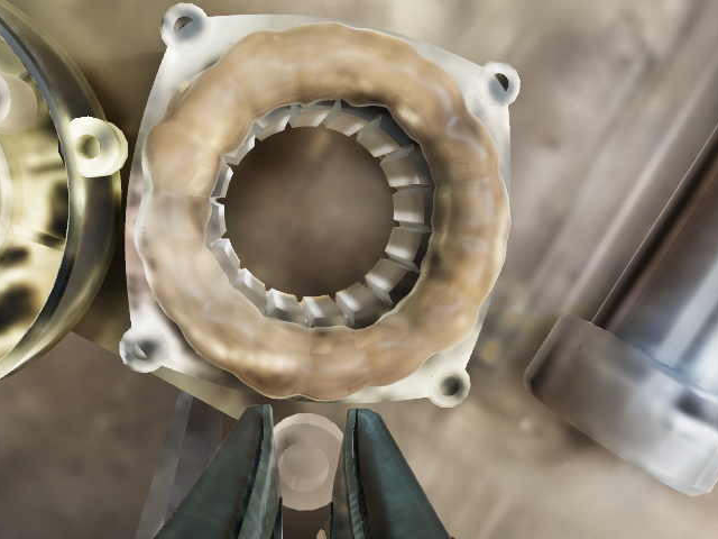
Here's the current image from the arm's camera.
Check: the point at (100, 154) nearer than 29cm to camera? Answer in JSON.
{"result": true}
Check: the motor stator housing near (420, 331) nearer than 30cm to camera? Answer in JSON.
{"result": true}
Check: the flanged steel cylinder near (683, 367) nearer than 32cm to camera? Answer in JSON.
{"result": true}
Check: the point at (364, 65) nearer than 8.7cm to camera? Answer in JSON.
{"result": false}
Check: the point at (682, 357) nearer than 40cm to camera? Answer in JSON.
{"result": true}
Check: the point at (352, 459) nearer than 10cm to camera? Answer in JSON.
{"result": true}
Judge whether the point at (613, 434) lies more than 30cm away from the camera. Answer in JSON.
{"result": false}
